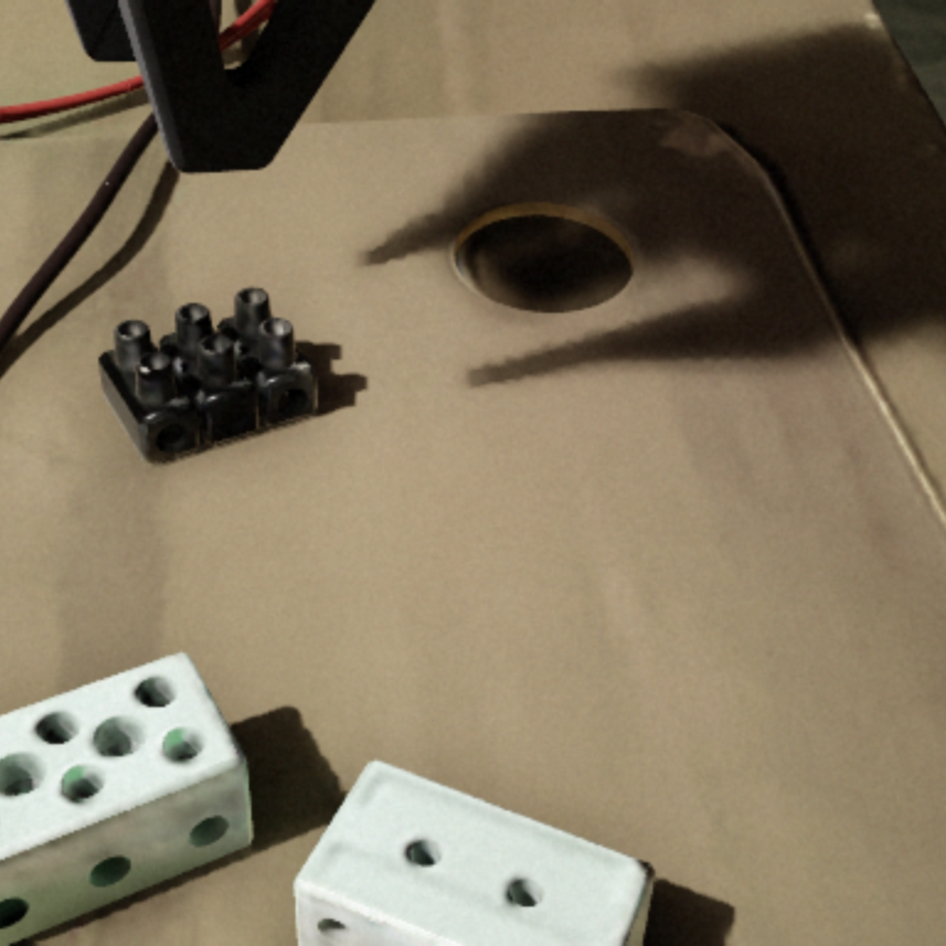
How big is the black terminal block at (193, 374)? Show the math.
Actual size: about 3.3 cm
Edges: (107, 401), (295, 343)
Size in the image = sqrt((295 - 107)^2 + (401 - 343)^2) = 197 px
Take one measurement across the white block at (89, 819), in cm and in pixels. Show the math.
Actual size: about 2.6 cm
Edges: (47, 699), (118, 898)
Size in the image = sqrt((118 - 47)^2 + (898 - 699)^2) = 211 px
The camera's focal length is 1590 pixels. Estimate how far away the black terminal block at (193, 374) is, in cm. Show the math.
Depth = focal length * actual size / size in the image = 1590 * 3.3 / 197 = 26.6 cm
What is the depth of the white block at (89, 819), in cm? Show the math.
Depth = focal length * actual size / size in the image = 1590 * 2.6 / 211 = 19.6 cm
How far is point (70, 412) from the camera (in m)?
0.27
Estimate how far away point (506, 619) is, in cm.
23.8
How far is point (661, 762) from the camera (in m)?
0.22
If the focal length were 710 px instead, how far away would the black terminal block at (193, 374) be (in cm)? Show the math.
Depth = focal length * actual size / size in the image = 710 * 3.3 / 197 = 11.9 cm
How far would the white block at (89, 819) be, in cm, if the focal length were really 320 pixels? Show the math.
Depth = focal length * actual size / size in the image = 320 * 2.6 / 211 = 3.9 cm
